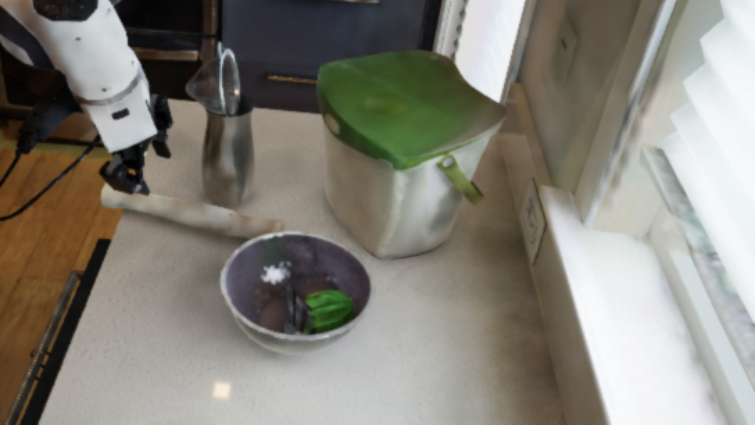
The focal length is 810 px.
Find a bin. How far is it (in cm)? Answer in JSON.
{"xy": [382, 143], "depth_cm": 106.0}
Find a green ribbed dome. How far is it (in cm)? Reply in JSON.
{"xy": [340, 307], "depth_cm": 104.5}
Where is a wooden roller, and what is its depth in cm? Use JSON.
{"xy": [228, 218], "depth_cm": 118.9}
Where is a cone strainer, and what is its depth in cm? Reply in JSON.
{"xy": [219, 96], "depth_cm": 115.2}
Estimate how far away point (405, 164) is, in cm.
104.6
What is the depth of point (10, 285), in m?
2.35
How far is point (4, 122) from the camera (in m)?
2.79
